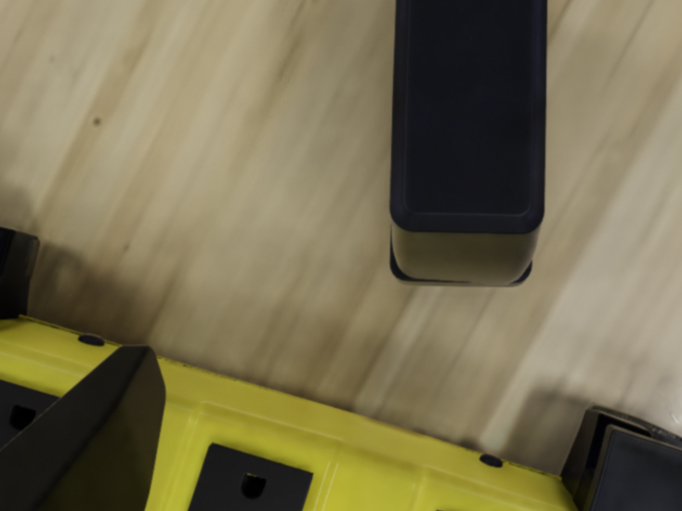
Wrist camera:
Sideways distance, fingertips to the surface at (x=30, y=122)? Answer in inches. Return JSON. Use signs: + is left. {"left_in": 5}
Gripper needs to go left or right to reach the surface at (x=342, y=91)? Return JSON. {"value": "left"}
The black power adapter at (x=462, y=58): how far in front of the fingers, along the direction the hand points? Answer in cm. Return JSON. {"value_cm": 7}
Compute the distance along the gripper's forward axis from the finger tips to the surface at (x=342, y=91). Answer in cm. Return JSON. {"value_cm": 13}
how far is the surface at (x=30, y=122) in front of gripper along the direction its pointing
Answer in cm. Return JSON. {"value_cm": 13}
